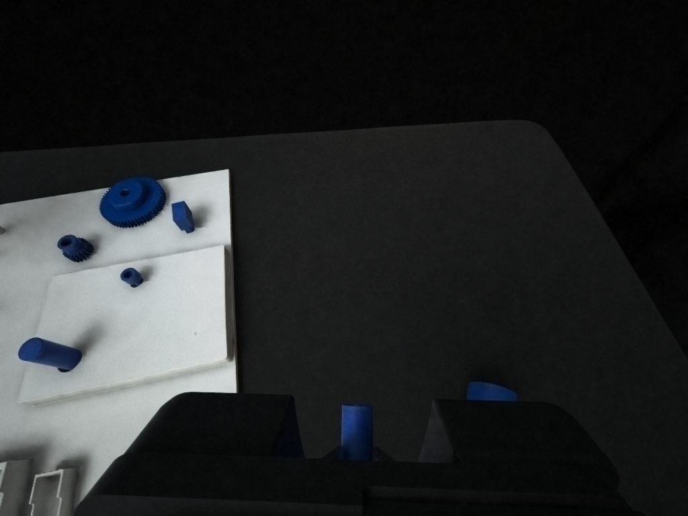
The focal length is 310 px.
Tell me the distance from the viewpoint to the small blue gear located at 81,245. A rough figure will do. I'd say 0.29 m.
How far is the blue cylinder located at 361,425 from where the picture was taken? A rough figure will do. 0.14 m, roughly.
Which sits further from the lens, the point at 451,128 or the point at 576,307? Looks like the point at 451,128.
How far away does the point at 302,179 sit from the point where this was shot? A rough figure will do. Its depth is about 0.36 m.
